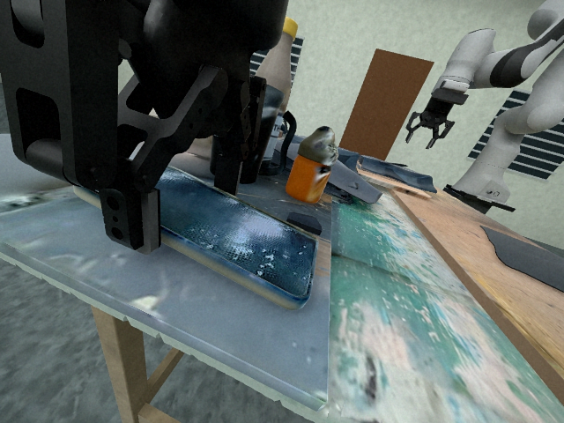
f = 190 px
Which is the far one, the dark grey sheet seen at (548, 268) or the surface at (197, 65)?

The dark grey sheet seen at (548, 268).

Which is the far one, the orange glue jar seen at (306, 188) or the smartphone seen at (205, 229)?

The orange glue jar.

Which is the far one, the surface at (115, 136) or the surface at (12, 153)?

The surface at (12, 153).

